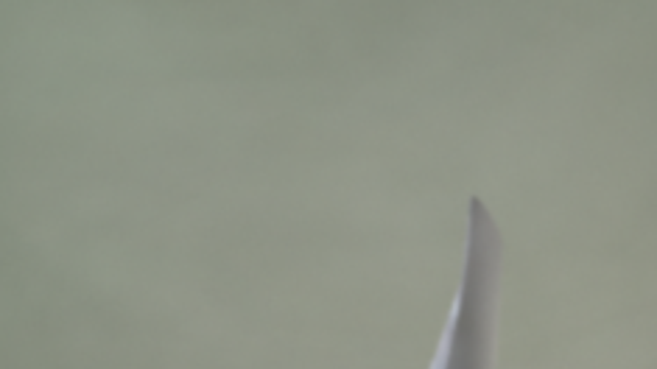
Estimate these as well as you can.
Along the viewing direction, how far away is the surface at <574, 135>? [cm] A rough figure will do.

I'd say 43cm.

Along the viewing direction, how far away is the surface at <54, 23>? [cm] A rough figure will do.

I'd say 42cm.

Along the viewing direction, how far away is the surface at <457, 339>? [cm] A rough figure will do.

I'd say 9cm.

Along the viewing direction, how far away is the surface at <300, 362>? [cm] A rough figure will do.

I'd say 40cm.

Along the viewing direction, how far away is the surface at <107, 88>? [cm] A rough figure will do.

I'd say 42cm.

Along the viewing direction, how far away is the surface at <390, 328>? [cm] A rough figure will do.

I'd say 41cm.

